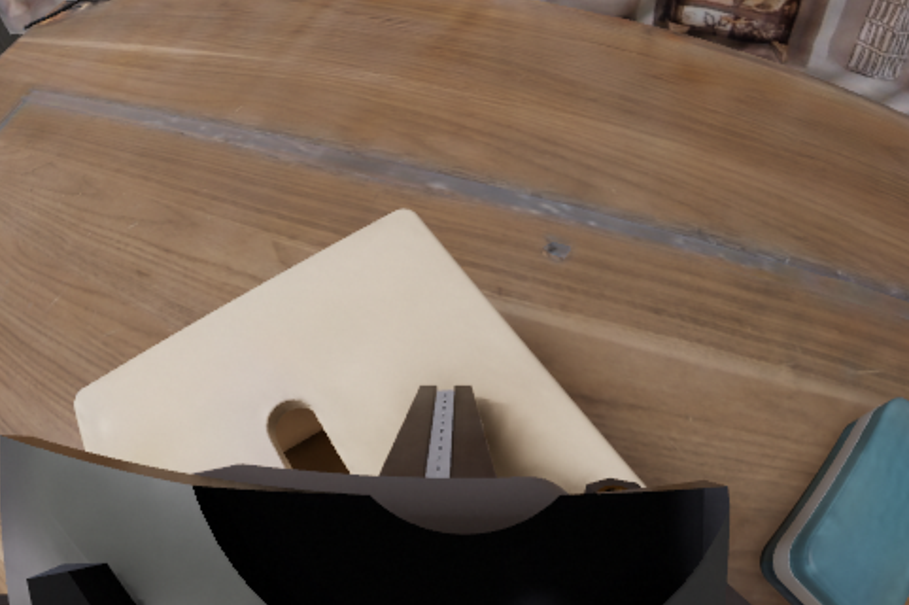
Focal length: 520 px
Prompt: Before grasping the small teal case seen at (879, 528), what lateral and vertical alignment move is needed?
[a] right by 7.9 in and down by 3.5 in [b] right by 7.9 in and up by 3.5 in [c] left by 7.9 in and down by 3.5 in [d] left by 7.9 in and up by 3.5 in
Response: a

Prompt: Before grasping point (677, 55), what lateral and vertical alignment move is needed?
[a] right by 8.1 in and down by 7.5 in [b] left by 8.1 in and down by 7.5 in [c] left by 8.1 in and up by 7.5 in [d] right by 8.1 in and up by 7.5 in
Response: d

Prompt: Before grasping point (824, 178), what lateral and vertical alignment move is needed?
[a] left by 11.8 in and up by 3.0 in [b] left by 11.8 in and down by 3.0 in [c] right by 11.8 in and down by 3.0 in [d] right by 11.8 in and up by 3.0 in
Response: d

Prompt: Before grasping point (418, 235), what lateral and vertical alignment move is needed?
[a] left by 0.5 in and down by 1.9 in [b] left by 0.5 in and up by 1.9 in
Response: b

Prompt: How far ahead along the tool axis is the small teal case from the TCP?
[a] 0.7 in [b] 1.3 in
Response: a

Prompt: fingertips to point (418, 235), forward component along the tool axis only?
[a] 2.2 in [b] 3.3 in
Response: a

